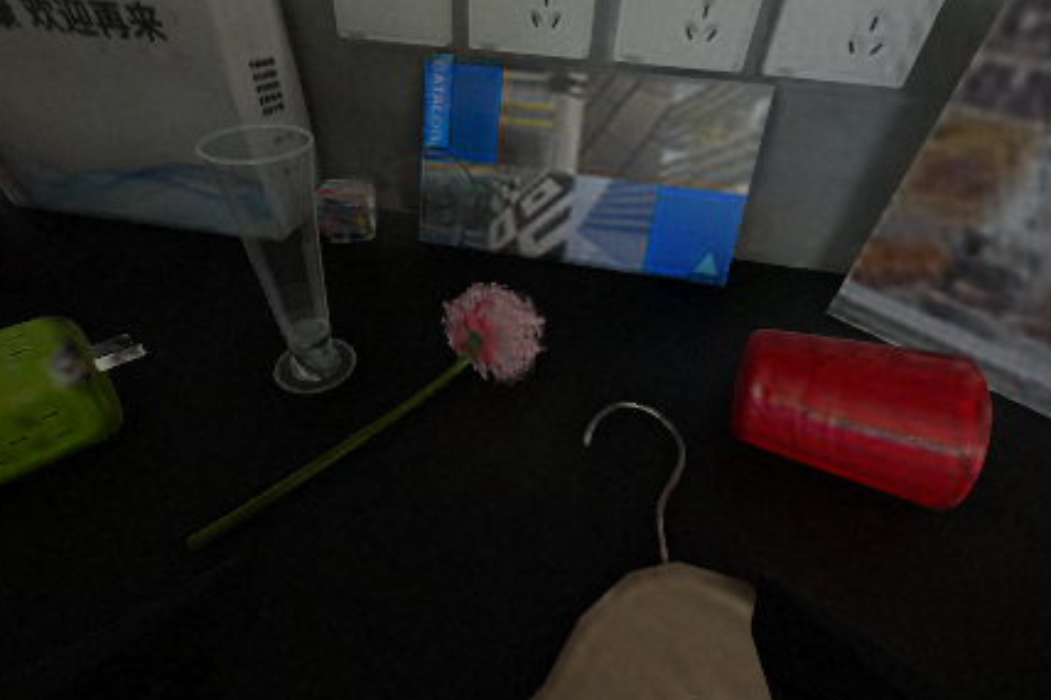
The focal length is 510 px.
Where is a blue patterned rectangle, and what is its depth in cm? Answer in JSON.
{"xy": [676, 185], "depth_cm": 37.8}
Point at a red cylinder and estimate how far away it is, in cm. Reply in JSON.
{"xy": [934, 433], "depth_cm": 21.3}
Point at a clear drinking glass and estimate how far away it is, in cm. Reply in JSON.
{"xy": [276, 212], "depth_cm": 22.6}
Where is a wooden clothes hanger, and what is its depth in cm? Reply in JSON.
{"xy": [637, 674], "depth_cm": 18.1}
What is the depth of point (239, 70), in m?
0.35
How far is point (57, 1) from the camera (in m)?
0.31
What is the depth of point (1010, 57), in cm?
26.2
